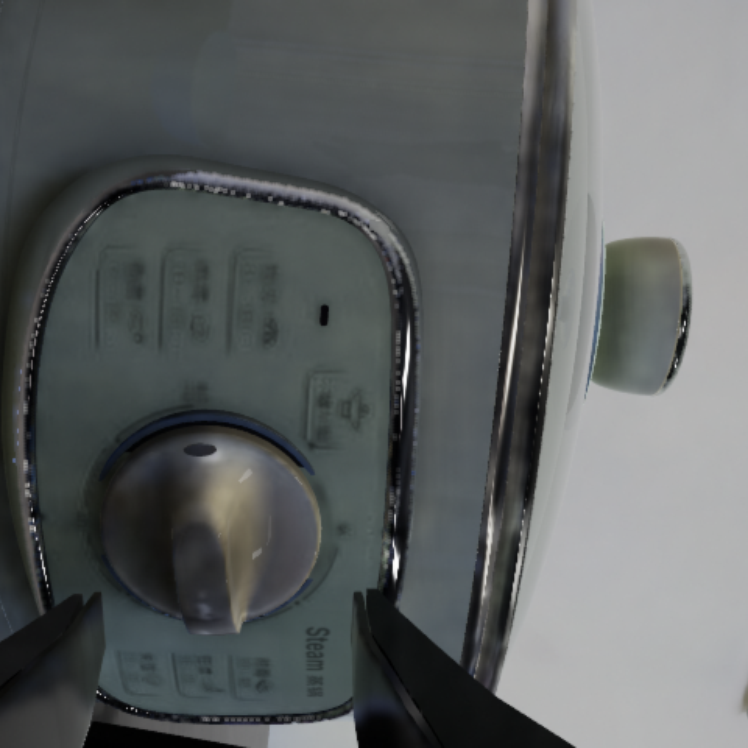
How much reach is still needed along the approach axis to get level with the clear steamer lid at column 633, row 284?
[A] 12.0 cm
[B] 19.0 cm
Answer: [A]
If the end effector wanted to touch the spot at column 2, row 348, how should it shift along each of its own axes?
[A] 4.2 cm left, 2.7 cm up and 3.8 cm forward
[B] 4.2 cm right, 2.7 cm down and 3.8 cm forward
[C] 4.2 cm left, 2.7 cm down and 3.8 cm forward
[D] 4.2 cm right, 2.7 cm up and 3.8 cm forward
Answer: [A]
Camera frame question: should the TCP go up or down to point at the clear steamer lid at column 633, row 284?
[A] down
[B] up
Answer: [B]
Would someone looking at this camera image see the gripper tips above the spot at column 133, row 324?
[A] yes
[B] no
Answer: [B]
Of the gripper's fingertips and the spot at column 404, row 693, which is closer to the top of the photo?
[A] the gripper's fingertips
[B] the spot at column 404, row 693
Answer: [A]
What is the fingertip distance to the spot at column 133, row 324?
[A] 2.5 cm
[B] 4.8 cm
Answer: [B]
